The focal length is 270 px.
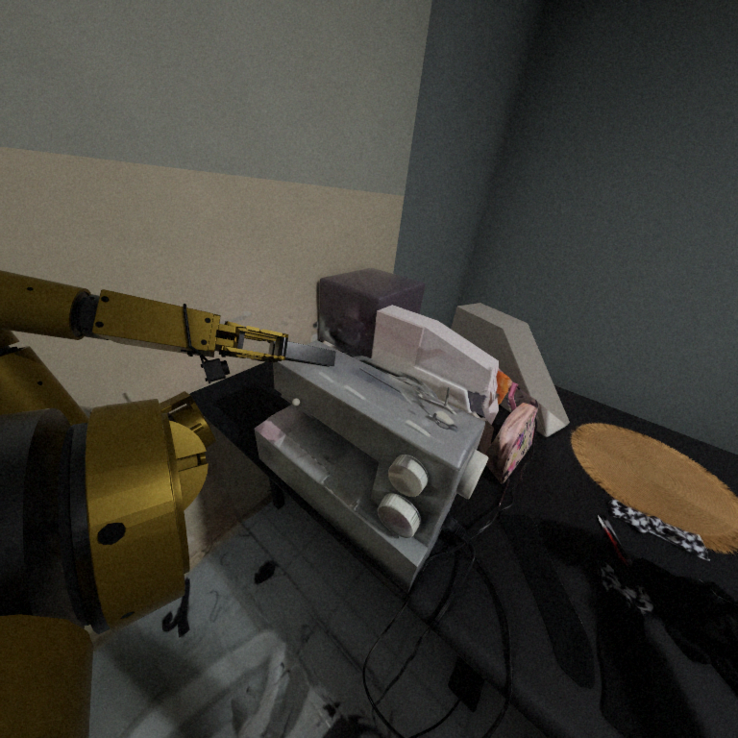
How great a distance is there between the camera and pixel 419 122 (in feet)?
3.883

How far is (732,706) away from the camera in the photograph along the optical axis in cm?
38.6

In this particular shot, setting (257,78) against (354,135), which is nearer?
(257,78)

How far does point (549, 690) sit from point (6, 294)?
2.535 ft

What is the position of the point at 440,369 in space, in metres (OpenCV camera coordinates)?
(0.219, 0.001, 0.824)

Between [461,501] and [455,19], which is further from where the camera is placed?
[455,19]

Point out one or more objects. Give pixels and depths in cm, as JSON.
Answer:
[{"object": "pink floral pouch", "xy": [499, 453], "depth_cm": 62.7}, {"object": "flat dark cloth", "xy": [540, 579], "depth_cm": 49.4}, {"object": "grey sewing machine", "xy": [400, 449], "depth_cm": 39.8}, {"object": "crumpled black garment", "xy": [701, 637], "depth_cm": 44.1}, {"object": "round straw placemat", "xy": [606, 455], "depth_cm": 77.2}, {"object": "black power cord", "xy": [453, 528], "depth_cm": 51.5}]

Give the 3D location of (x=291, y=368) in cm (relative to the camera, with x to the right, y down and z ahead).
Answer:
(-14.6, -0.1, 50.9)

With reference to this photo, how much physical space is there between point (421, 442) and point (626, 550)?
1.834 ft

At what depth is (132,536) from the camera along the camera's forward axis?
0.092 m

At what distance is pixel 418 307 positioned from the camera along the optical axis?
3.803 feet

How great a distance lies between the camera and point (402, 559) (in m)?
0.438

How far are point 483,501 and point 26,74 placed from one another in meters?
1.112

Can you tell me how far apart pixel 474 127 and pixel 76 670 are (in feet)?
7.293

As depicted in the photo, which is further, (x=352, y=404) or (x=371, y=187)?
(x=371, y=187)

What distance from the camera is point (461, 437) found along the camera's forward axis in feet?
1.295

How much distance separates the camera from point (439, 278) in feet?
6.732

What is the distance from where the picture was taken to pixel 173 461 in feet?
0.367
